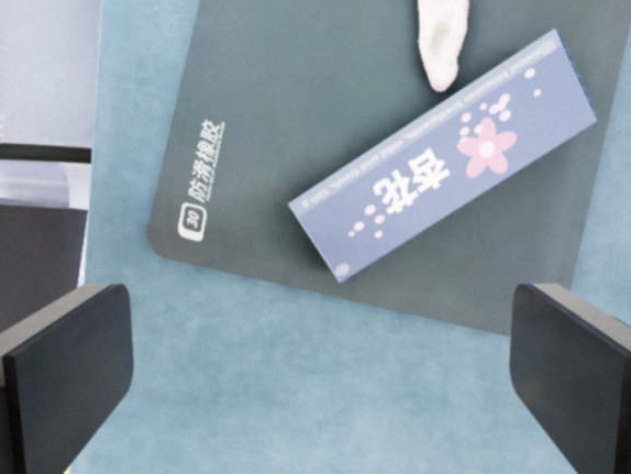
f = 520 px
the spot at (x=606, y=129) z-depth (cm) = 29.6
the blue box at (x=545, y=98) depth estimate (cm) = 25.9
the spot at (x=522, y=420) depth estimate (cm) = 30.4
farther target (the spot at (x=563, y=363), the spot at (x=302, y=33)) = spot at (x=302, y=33)
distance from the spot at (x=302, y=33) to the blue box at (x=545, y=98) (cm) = 14.0
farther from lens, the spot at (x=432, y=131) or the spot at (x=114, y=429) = spot at (x=114, y=429)
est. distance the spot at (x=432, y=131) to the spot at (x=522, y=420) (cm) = 17.8
